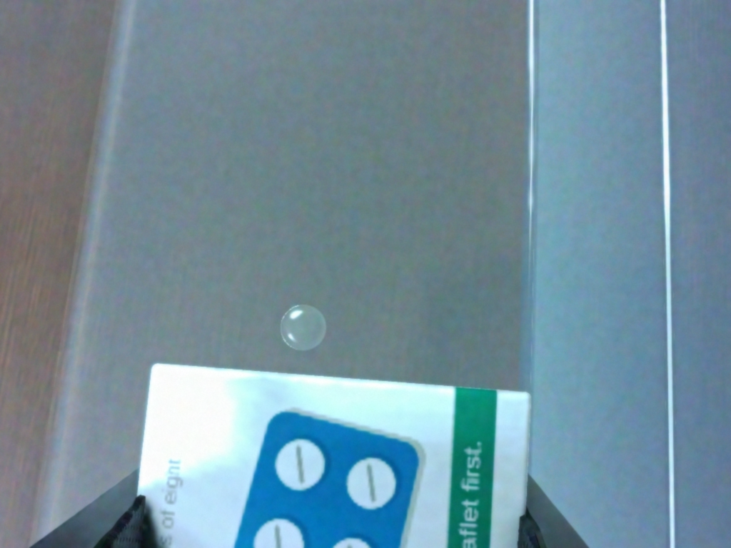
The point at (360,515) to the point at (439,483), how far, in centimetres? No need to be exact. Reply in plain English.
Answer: It comes to 1 centimeter.
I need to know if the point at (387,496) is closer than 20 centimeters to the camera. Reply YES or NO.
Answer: YES
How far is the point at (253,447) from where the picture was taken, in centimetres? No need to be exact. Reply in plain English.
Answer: The depth is 8 centimeters.
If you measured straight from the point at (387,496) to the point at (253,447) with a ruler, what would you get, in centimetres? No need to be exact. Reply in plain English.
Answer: The distance is about 2 centimeters.
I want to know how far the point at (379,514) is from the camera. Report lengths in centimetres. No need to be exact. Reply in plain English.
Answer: Roughly 8 centimeters from the viewpoint.
